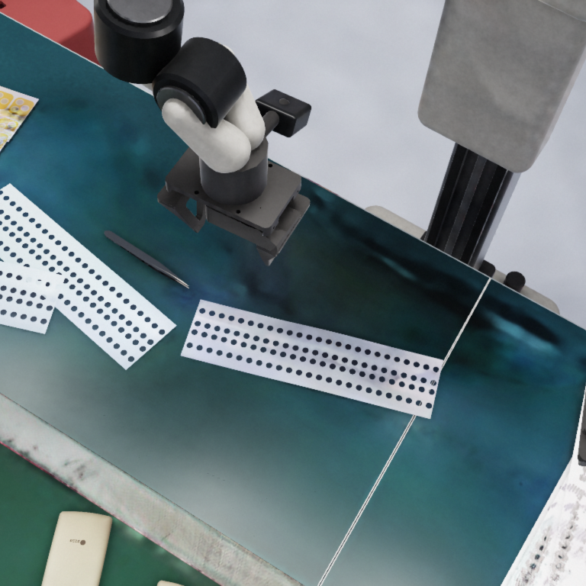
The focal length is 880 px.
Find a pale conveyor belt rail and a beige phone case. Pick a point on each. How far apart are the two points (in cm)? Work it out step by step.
Pale conveyor belt rail: pixel (14, 426), depth ≈ 96.1 cm
Beige phone case: pixel (69, 544), depth ≈ 90.0 cm
Difference across the image ≈ 13.6 cm
Depth difference = 96.1 - 90.0 = 6.1 cm
Total distance = √(difference across the image² + depth difference²) = √(13.6² + 6.1²) = 14.9 cm
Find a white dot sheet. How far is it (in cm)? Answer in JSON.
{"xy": [98, 315], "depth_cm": 103.9}
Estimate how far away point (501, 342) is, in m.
1.08
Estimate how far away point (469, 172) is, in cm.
138.9
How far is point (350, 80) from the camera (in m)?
2.30
